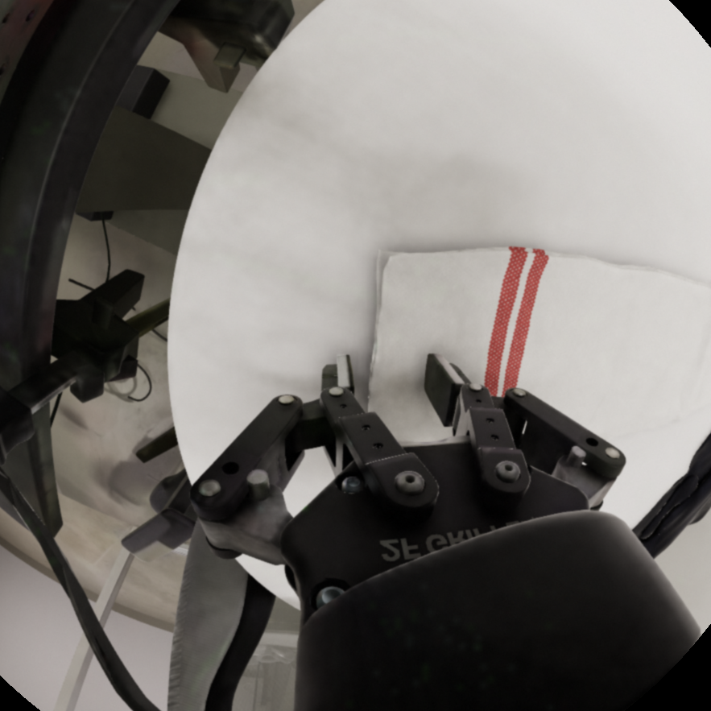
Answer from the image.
<question>Pixel <514, 155> — depth in millimetres? Digits only.</question>
<answer>133</answer>
<question>I'd like the distance from the camera to the black cloth near <651, 522>. Report lengths in millimetres. Digits only.</question>
<answer>314</answer>
<question>Which is at less depth: pixel <405, 43> or pixel <655, 183>?</question>
<answer>pixel <405, 43></answer>
<question>I need to know which is nearer the camera, pixel <360, 351> or pixel <312, 581>.</question>
<answer>pixel <312, 581></answer>
